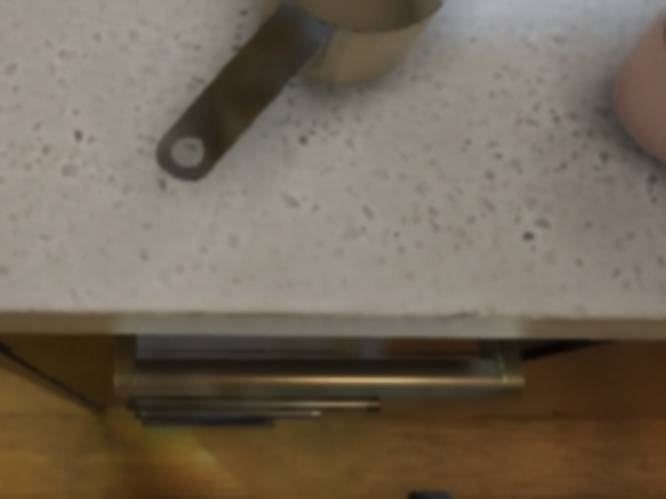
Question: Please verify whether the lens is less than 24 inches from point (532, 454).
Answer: No.

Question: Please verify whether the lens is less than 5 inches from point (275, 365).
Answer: No.

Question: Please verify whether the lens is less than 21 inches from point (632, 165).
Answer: Yes.

